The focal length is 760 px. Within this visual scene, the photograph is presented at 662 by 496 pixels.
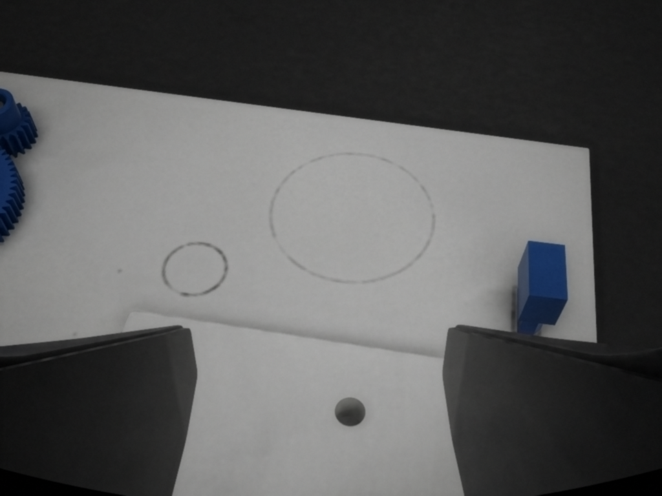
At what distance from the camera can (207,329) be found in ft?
0.791

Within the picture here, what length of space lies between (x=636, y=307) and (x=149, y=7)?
0.257m

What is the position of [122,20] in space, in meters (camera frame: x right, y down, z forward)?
(-0.098, -0.108, 0.360)

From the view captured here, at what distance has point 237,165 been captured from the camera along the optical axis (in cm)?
30.0

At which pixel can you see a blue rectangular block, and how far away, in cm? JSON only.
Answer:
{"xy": [542, 278], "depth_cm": 23.9}

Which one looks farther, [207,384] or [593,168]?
[593,168]

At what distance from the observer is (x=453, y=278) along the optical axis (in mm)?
270

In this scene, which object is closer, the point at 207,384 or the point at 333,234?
the point at 207,384

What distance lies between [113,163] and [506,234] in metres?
0.154

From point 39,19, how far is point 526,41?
0.751ft

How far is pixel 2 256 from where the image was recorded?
0.895 ft

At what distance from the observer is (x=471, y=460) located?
107 millimetres

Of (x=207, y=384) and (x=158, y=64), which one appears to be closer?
(x=207, y=384)

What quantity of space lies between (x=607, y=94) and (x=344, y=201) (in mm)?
135

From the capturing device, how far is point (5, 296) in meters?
0.263

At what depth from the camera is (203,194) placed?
0.291 meters

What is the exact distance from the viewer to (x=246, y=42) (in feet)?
1.153

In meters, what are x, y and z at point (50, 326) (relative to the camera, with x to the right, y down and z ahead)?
(-0.095, 0.026, 0.256)
